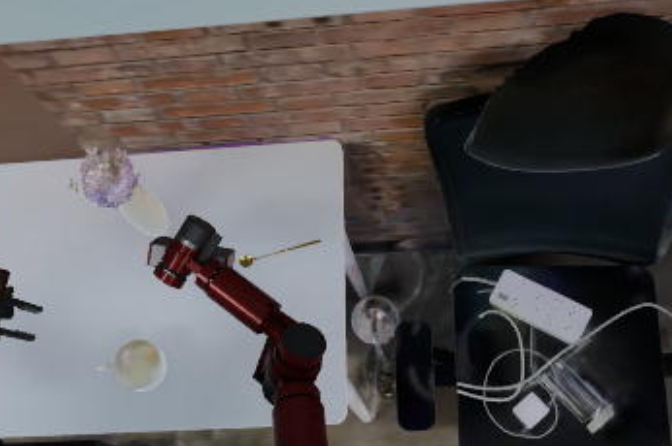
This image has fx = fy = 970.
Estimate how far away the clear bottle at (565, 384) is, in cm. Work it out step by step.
Physical size ≈ 14.7 cm
Edges: (545, 365), (596, 415)
Size in pixels = √((596 - 545)² + (415 - 365)²) = 71 px
Distance from the camera = focal length · physical size / size in pixels = 970 · 14.7 / 71 = 200.8 cm
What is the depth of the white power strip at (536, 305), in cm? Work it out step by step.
Physical size ≈ 21.7 cm
Edges: (496, 285), (584, 329)
Size in pixels = √((584 - 496)² + (329 - 285)²) = 98 px
Distance from the camera = focal length · physical size / size in pixels = 970 · 21.7 / 98 = 214.8 cm
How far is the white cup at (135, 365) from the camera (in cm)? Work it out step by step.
Physical size ≈ 10.5 cm
Edges: (118, 383), (157, 345)
Size in pixels = √((157 - 118)² + (383 - 345)²) = 54 px
Distance from the camera = focal length · physical size / size in pixels = 970 · 10.5 / 54 = 188.6 cm
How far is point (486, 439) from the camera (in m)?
2.144
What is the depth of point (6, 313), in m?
1.670
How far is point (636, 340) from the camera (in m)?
2.178
